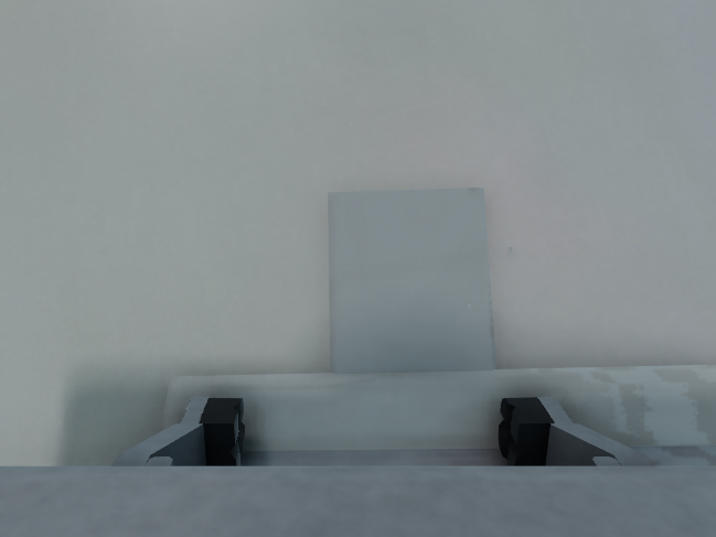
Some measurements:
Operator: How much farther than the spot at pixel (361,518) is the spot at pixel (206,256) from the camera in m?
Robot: 0.088 m
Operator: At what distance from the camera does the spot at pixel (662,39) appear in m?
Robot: 0.217 m
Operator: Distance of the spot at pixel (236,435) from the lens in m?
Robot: 0.166 m
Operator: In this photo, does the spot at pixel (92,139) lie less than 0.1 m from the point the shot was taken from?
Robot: No
